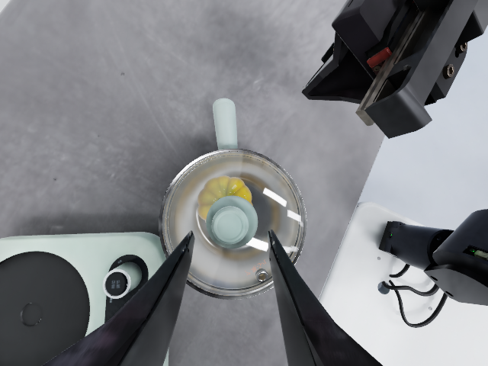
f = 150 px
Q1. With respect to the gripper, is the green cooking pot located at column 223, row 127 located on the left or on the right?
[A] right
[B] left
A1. B

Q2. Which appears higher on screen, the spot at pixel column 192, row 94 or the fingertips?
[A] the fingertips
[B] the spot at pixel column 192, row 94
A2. B

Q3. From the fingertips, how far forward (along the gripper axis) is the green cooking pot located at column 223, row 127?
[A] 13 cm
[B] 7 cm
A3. A

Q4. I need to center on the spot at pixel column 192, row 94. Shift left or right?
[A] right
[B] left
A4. B

